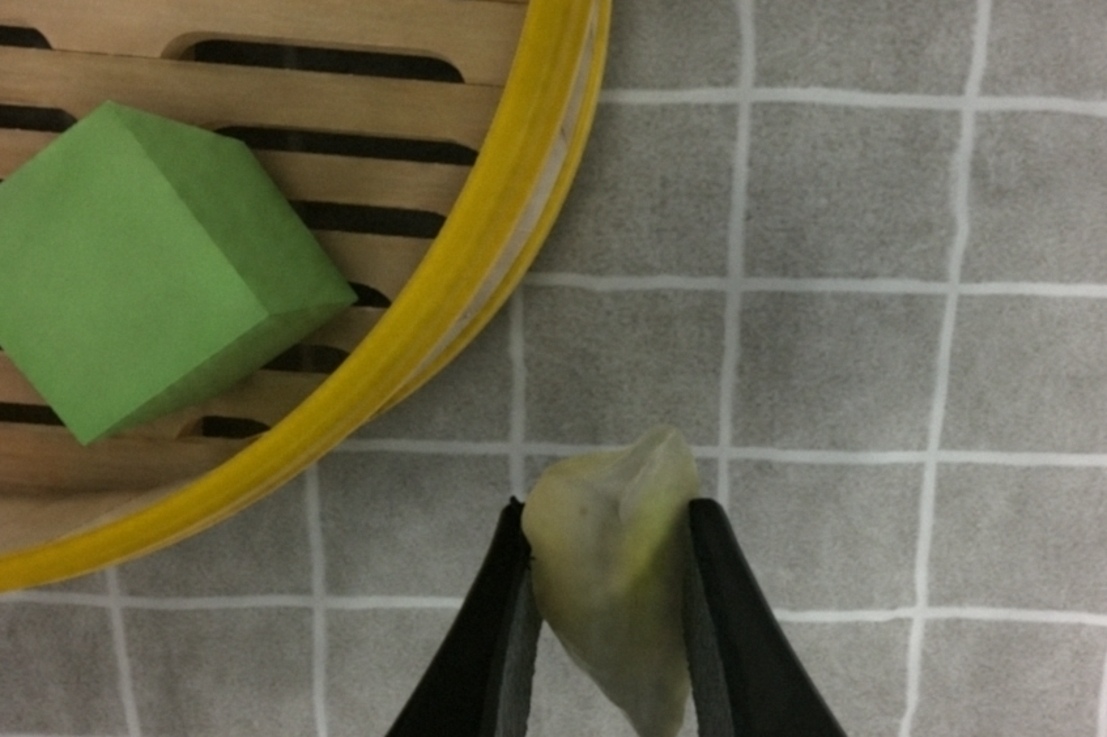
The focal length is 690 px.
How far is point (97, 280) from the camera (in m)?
0.093
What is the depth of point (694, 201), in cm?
14.6
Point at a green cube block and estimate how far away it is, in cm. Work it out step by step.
Location: (105, 303)
Edges: (14, 363), (266, 173)
Span in the image = √((266 − 14)² + (363 − 173)²) = 316 px
True span ≈ 4.6 cm
Distance from the camera = focal length × true span / span in the image = 690 × 4.6 / 316 = 10.0 cm
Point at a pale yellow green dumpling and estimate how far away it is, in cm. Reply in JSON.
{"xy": [622, 524], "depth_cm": 9.8}
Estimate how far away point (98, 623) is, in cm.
16.4
